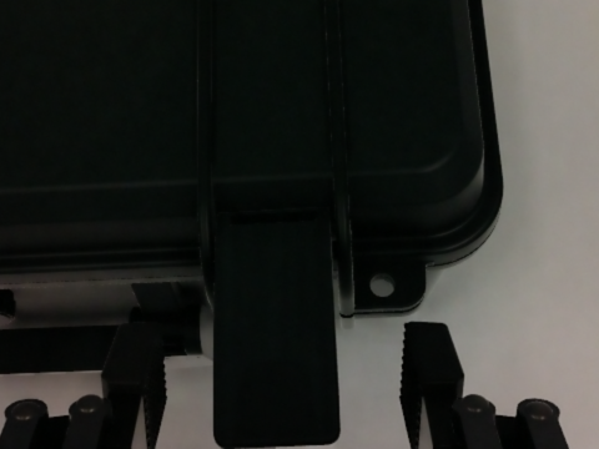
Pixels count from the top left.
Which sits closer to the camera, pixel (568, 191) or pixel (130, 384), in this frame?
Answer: Going with pixel (130, 384).
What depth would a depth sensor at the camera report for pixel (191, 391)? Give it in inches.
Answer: I'd estimate 12.4 inches.
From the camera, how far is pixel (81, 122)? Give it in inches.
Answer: It's 8.2 inches away.
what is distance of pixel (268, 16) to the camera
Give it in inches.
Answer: Looks like 8.4 inches.
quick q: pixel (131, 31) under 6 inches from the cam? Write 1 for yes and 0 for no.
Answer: 0
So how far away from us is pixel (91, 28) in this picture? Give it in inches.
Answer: That's 8.5 inches.
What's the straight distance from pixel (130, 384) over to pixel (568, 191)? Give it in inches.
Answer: Looks like 8.6 inches.
